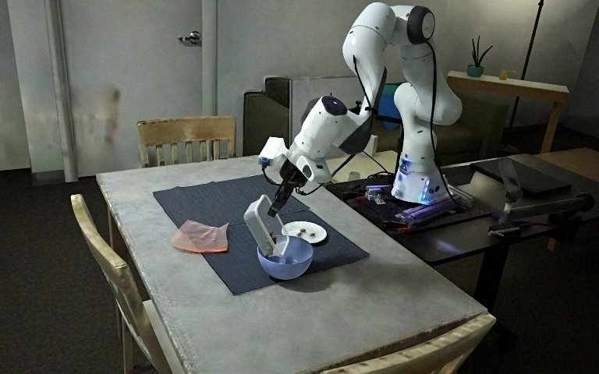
How far are the surface at 149,233 and the chair at 146,133 from each other? [cm] A rough figure will do. Use a full sentence.
The direct distance between the surface at 149,233 and the chair at 146,133 works out to 67 cm.
Which one is more in the foreground, the clear plastic box at 260,234 or the chair at 146,133? Use a full sentence.
The nearer to the camera, of the clear plastic box at 260,234 and the chair at 146,133, is the clear plastic box.
Checking: how far is the clear plastic box at 260,234 from the surface at 193,209? [cm] A rough figure will do. Use a full sentence.
The direct distance between the clear plastic box at 260,234 and the surface at 193,209 works out to 46 cm.
Is the surface at 149,233 at a shallower depth than the surface at 457,273?
yes
what is distance between the surface at 169,306 and the surface at 313,127
[cm] A rough figure will do. Use a full sentence.
The surface at 169,306 and the surface at 313,127 are 55 cm apart.
